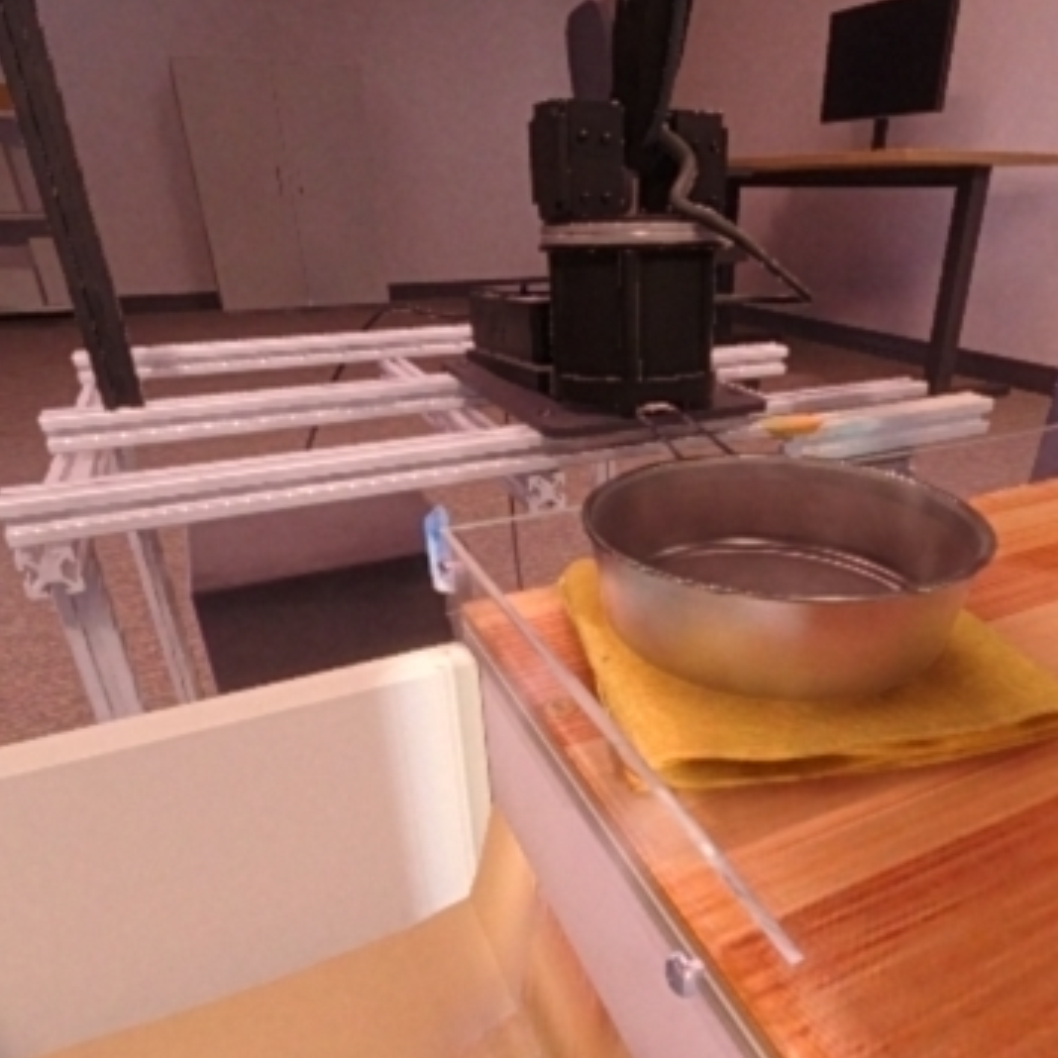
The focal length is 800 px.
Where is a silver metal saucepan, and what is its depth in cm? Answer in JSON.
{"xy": [818, 586], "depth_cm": 22.2}
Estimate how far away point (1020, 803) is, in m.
0.159
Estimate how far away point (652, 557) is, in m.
0.234
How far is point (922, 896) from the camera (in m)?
0.138
